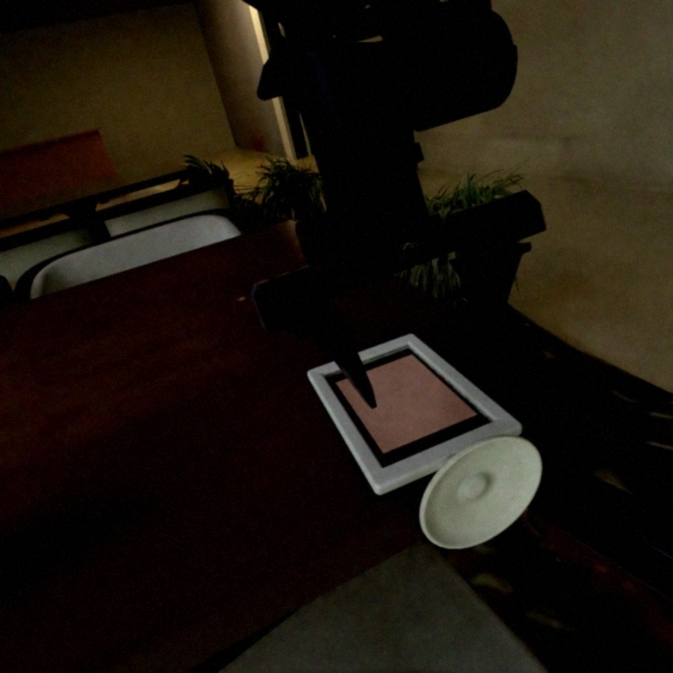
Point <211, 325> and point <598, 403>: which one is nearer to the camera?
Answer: point <598, 403>
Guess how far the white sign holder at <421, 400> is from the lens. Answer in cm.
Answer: ~37.8 centimetres
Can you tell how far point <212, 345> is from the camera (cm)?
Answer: ~55.5 centimetres
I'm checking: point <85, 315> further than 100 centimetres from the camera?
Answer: nope
